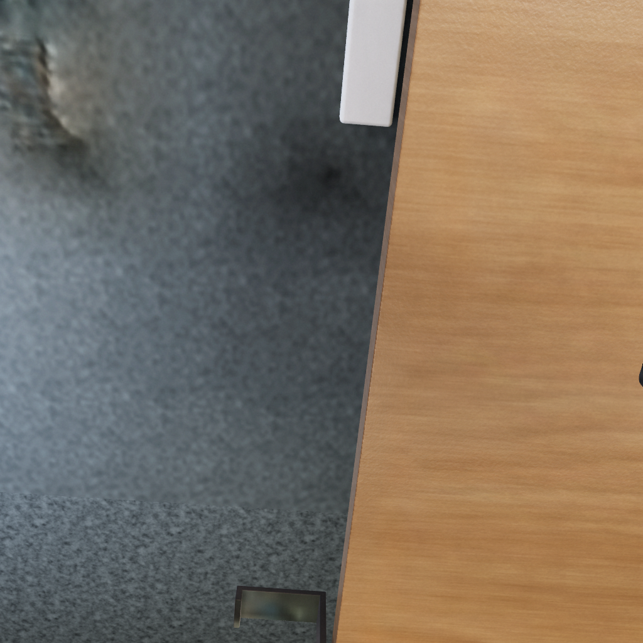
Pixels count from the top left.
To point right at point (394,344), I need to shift 2.7 cm right and 7.4 cm down.
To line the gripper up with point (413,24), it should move 2.8 cm right and 2.6 cm up.
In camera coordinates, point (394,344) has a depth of 23.6 cm.
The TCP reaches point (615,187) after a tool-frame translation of 9.2 cm right, 1.9 cm down and 12.7 cm forward.
